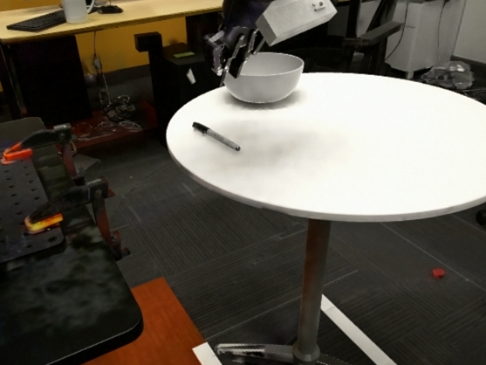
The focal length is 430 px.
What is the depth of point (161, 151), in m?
2.371
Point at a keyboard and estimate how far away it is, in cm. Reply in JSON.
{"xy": [34, 24], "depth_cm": 169.0}
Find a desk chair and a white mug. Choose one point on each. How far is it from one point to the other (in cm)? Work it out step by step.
Desk chair: at (380, 13), depth ≈ 207.3 cm
White mug: at (75, 6), depth ≈ 168.5 cm
Gap in the image plane ≈ 136.5 cm
Depth gap = 207.3 - 168.5 = 38.8 cm
Total distance = √(gap in the image plane² + depth gap²) = √(136.5² + 38.8²) = 141.9 cm
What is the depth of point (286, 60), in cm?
92.9
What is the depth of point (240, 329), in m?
1.314
